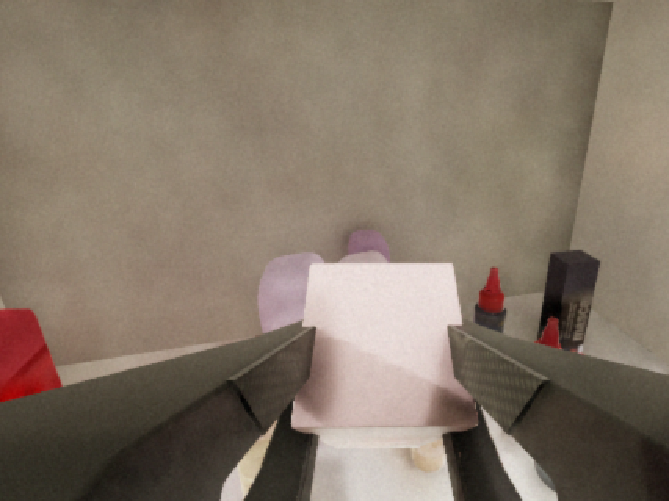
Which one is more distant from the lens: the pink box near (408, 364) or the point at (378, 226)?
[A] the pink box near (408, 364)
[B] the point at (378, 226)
B
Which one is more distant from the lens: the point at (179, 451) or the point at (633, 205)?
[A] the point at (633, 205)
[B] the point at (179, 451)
A
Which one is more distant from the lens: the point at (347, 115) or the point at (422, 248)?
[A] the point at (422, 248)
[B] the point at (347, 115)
A
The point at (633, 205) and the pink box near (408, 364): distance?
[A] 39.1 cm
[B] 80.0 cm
A
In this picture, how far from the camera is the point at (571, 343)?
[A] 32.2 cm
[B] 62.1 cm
A
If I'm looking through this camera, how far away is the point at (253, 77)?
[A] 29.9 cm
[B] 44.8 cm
A
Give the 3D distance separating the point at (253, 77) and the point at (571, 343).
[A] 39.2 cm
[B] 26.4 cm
A
